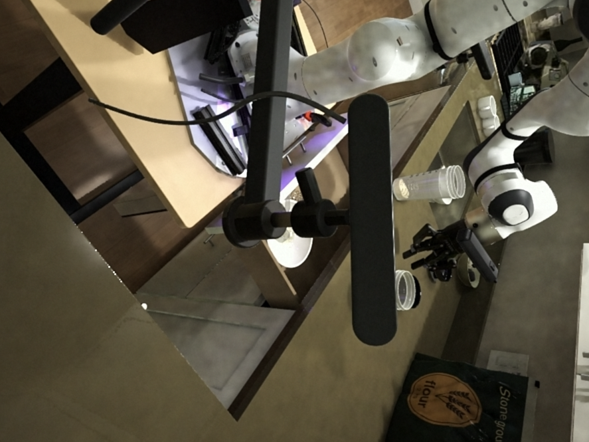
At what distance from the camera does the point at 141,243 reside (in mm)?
1566

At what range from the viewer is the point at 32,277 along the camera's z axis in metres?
0.496

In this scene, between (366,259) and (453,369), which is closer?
(366,259)

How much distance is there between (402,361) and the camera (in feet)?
3.811

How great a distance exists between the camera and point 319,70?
798 mm

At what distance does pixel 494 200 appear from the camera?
799 mm

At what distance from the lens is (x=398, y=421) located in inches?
42.06

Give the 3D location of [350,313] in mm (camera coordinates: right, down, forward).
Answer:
(137, 225, 985)

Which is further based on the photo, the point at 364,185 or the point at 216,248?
the point at 216,248

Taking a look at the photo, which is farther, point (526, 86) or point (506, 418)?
point (526, 86)

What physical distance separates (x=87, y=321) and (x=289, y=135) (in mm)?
674

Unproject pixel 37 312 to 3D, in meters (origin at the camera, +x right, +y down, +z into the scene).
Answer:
(-0.309, 0.110, 0.499)

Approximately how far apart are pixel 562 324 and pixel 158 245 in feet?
4.806

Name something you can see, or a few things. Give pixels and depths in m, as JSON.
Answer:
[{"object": "tall clear plastic cup", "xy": [440, 185], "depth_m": 1.083}]

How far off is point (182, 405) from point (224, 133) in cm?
52.0

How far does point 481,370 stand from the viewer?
107.7 centimetres

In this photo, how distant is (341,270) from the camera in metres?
0.970

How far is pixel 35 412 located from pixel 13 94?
1160 millimetres
